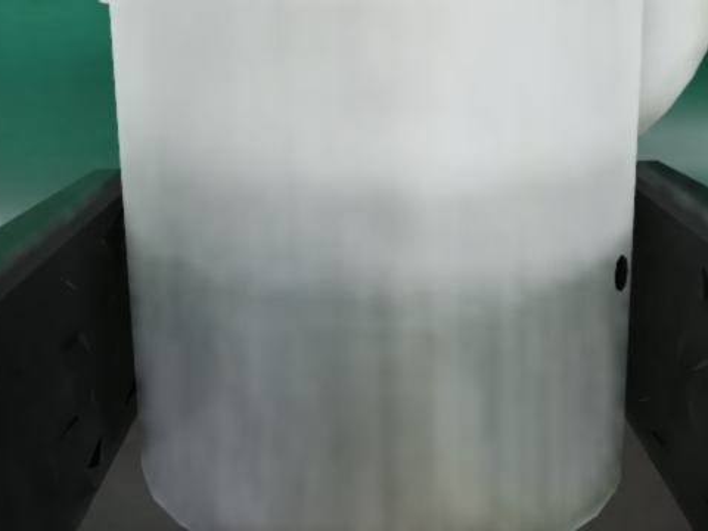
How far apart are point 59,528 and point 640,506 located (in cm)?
17.9

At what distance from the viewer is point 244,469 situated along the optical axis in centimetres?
4.9

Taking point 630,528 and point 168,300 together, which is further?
point 630,528

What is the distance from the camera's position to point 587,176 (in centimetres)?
4.8

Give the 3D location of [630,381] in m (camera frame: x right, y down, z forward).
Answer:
(0.029, 0.012, 0.066)

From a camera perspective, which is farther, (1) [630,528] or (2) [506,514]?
(1) [630,528]

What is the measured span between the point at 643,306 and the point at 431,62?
3.6cm

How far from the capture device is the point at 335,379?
0.149 feet

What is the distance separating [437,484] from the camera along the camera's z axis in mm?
46

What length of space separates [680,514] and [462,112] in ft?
0.63

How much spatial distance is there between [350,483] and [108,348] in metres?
0.03

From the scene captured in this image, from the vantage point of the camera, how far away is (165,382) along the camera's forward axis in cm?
5.3

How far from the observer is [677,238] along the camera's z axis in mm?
56

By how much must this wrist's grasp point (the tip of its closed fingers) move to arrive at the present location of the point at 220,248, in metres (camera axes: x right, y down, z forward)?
(-0.013, -0.001, -0.031)

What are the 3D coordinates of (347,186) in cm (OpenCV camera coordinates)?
(0.0, -0.5, 4.3)

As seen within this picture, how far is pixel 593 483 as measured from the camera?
0.05 m

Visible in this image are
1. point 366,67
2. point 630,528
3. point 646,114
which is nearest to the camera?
point 366,67

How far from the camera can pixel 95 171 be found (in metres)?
0.07

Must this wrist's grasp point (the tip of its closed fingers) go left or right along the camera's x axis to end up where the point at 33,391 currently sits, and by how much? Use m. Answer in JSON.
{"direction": "left", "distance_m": 0.027}

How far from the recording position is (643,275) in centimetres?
6.3

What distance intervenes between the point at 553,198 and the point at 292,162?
19 millimetres

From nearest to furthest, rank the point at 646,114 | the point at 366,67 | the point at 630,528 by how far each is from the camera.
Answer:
the point at 366,67
the point at 646,114
the point at 630,528

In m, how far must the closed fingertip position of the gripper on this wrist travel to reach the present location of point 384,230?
0.03

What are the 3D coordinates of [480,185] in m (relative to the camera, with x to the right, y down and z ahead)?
(0.009, -0.006, 0.044)

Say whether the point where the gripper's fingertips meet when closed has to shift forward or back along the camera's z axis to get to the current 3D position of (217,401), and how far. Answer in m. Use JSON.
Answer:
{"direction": "back", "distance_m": 0.029}
